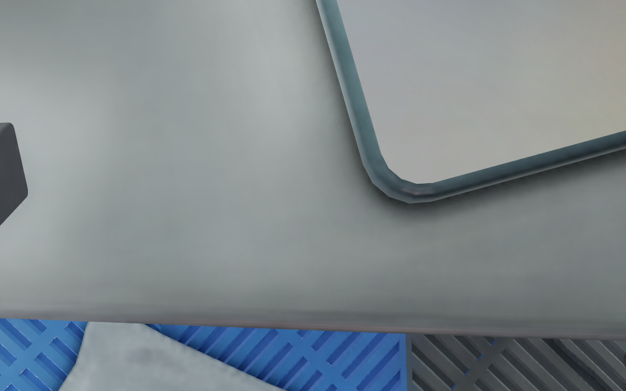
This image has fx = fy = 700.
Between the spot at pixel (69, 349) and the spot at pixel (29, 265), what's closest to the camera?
The spot at pixel (29, 265)
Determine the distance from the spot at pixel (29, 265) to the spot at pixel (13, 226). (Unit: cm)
1.0 centimeters
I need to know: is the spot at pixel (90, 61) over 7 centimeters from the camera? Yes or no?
Yes
